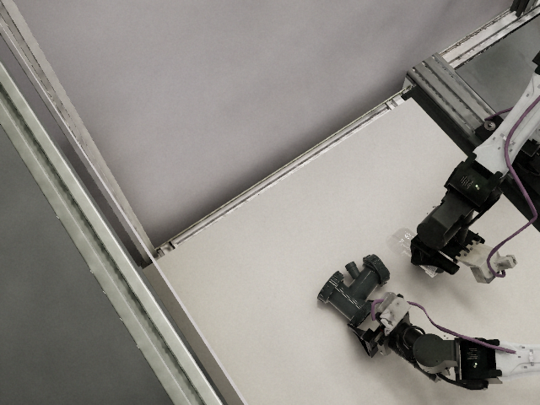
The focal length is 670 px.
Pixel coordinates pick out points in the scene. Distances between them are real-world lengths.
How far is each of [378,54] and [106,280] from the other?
3.327 feet

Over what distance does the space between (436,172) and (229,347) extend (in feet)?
1.924

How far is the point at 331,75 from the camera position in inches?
53.13

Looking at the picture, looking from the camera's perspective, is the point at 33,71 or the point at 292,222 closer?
the point at 33,71

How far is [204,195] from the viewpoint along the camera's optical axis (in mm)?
1432

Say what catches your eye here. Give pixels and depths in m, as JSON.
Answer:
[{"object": "union nut", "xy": [376, 262], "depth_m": 1.316}]

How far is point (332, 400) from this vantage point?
1273 millimetres

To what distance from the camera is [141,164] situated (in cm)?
118.0

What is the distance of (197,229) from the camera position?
1448 mm

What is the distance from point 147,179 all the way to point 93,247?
68.8cm

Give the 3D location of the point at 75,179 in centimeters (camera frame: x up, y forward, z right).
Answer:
(2.0, 57.1, -16.6)

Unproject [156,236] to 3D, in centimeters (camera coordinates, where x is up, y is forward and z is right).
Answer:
(-7.4, 144.9, -24.7)

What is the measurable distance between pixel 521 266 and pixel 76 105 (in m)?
0.934

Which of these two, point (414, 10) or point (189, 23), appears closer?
point (189, 23)

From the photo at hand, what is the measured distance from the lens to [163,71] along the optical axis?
100.7 cm

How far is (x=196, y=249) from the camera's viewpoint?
55.50 inches

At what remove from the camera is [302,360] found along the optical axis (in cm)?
130.6
